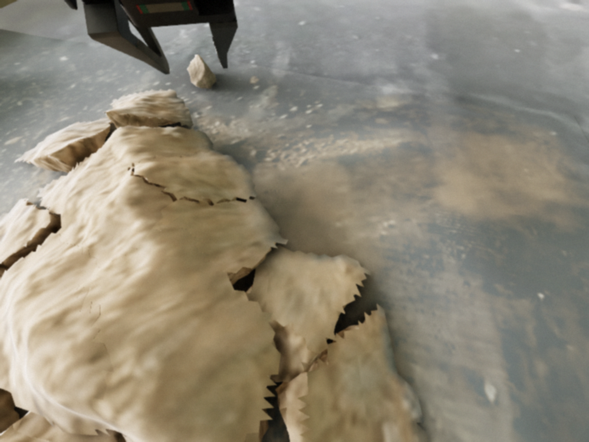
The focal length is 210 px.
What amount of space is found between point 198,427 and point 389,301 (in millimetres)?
112

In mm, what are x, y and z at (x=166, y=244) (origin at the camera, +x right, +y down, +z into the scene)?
(-64, 12, 103)

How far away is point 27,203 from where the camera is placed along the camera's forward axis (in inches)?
5.53

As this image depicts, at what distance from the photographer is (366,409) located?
9.7cm

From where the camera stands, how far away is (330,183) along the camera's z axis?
0.571 feet

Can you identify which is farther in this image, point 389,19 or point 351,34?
point 389,19

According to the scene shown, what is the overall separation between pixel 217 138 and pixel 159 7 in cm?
8.6

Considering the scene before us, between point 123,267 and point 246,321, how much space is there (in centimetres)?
6.0

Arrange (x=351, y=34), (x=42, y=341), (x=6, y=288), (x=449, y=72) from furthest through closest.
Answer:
(x=351, y=34) → (x=449, y=72) → (x=6, y=288) → (x=42, y=341)

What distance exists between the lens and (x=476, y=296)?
0.13 metres

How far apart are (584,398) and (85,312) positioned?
0.24 m

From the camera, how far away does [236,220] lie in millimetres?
141

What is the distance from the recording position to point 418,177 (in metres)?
0.18

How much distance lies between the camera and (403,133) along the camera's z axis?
8.00 inches

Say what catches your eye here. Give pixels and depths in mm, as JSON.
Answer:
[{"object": "beige jagged slab", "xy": [56, 367], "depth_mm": 67}]

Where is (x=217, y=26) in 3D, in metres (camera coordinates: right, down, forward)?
(-0.057, -0.144, 0.154)

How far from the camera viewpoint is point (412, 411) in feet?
0.34

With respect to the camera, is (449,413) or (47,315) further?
(449,413)
